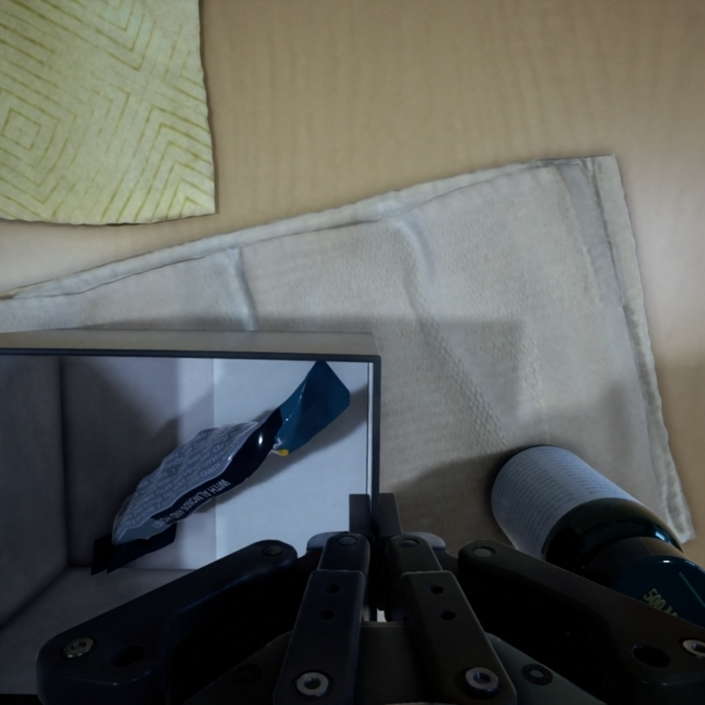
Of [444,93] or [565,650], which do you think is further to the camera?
[444,93]

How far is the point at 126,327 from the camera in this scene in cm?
25.3

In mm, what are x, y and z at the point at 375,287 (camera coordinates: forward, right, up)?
(255, 11, 31)

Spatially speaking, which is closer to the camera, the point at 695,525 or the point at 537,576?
the point at 537,576

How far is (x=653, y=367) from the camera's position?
0.263 meters

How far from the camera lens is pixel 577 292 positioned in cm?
25.4

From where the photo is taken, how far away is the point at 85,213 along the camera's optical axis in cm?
24.7

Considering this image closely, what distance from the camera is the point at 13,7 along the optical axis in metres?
0.242

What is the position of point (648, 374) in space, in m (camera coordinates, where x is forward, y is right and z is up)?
(0.263, 0.147, -0.011)

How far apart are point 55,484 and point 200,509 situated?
6.8 centimetres

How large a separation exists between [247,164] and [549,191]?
144 mm

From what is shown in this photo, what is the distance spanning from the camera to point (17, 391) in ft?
0.727

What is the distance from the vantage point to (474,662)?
3.36 inches

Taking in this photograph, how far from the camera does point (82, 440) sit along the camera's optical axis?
0.255 meters

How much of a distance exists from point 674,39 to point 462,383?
7.50 inches

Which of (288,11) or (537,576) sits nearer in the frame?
(537,576)

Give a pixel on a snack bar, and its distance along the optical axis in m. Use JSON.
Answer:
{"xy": [286, 432], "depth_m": 0.185}

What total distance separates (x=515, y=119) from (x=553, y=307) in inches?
3.60
